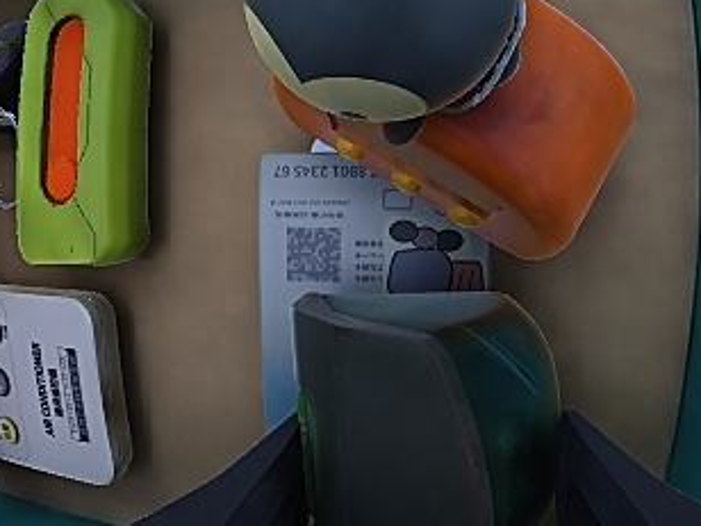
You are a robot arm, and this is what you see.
Q1. How big is the gap between the gripper tips and the remote control at <44, 358>?
A1. 103 mm.

